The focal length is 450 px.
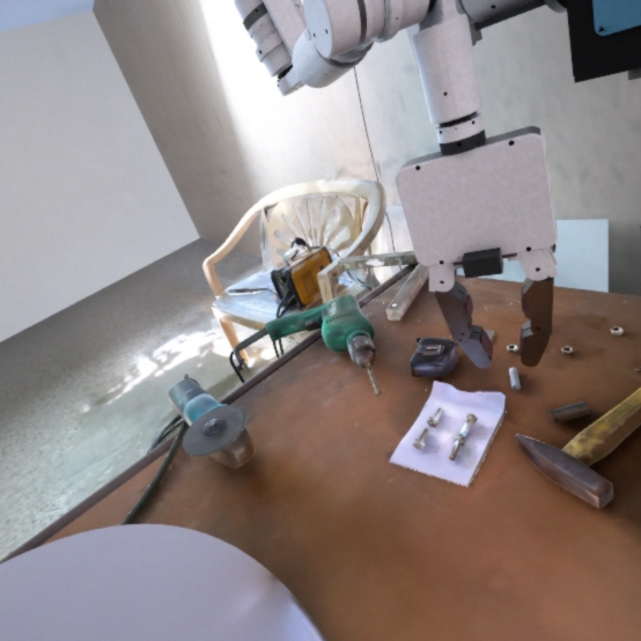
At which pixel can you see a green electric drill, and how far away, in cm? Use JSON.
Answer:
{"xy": [347, 326], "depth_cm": 79.2}

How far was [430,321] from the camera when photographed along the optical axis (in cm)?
83.5

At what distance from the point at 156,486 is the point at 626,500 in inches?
23.39

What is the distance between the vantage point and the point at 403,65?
1641mm

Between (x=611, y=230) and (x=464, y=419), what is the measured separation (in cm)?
107.4

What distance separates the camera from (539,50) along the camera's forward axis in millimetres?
1237

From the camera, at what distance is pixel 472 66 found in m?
0.438

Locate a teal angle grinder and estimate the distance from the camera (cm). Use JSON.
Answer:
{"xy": [226, 426], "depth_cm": 62.1}

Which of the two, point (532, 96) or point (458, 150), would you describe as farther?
point (532, 96)

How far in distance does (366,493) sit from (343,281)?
144.8 cm

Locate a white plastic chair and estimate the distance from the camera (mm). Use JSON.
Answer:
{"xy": [247, 302], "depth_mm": 2140}

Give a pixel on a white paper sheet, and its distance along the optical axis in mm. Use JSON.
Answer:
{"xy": [434, 442], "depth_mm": 587}

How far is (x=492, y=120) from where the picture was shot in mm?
1466

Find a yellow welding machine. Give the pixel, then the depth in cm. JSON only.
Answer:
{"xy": [299, 275], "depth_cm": 178.9}

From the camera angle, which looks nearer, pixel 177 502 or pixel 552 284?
pixel 552 284

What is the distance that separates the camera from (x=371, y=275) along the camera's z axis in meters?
1.794

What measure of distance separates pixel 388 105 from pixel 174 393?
1.530m

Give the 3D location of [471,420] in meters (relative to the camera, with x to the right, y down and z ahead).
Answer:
(0.191, 0.127, 0.586)

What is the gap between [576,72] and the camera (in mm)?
678

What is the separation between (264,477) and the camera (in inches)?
24.90

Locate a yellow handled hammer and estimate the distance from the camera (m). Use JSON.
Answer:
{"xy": [598, 493], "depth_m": 0.441}

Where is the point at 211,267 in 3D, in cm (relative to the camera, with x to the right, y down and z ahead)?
(-58.0, -27.8, 234.0)

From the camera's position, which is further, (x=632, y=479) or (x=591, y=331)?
(x=591, y=331)
